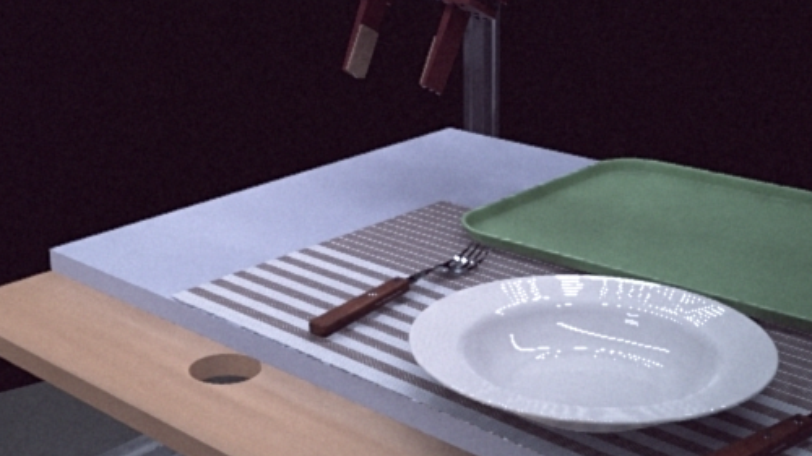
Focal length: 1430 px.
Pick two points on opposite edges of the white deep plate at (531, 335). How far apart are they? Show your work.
True span ≈ 21.3 cm
Edge pixels: (410, 352), (777, 352)
Apparent span = 777 - 410 = 367 px
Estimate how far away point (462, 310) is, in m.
0.922
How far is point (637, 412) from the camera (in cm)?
77.3
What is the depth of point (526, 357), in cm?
90.9
